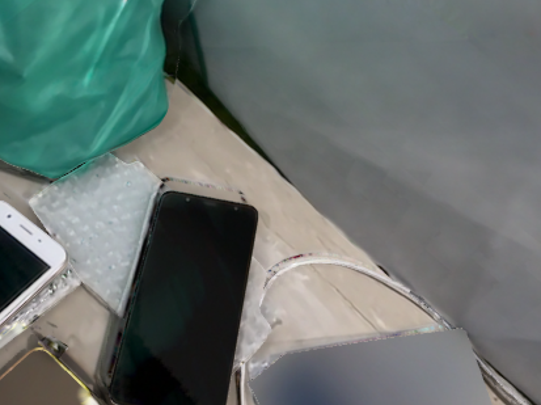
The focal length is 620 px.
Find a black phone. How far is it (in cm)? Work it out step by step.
Position in the image: (195, 252)
Endpoints: (129, 307), (239, 327)
Span in pixels = sqrt((239 - 129)^2 + (327 - 307)^2) = 112 px
True span: about 7.4 cm
Depth = focal length * true span / span in pixels = 620 * 7.4 / 112 = 41.0 cm
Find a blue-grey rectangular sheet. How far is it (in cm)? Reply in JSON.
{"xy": [417, 392], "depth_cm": 41.6}
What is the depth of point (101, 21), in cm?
41.7
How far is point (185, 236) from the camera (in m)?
0.44
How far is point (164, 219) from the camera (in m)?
0.45
